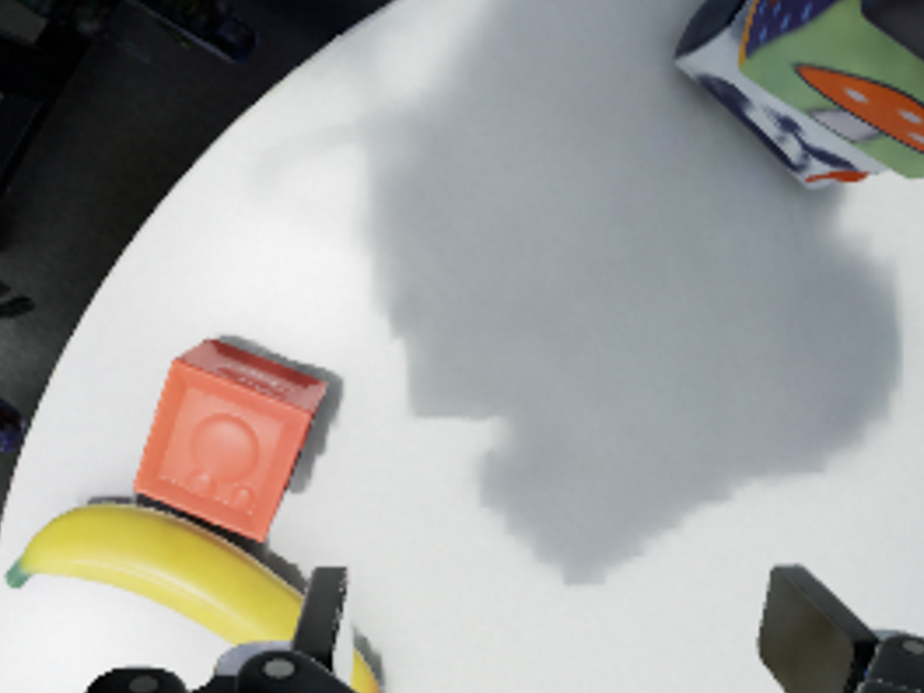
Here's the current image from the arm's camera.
How wide should I open the fingers to get around the red-orange cube at (x=215, y=425) (mm)?
Answer: 54 mm
I'm wondering how far the red-orange cube at (x=215, y=425) is from the yellow banana at (x=201, y=561). In mm, please.
Answer: 67 mm
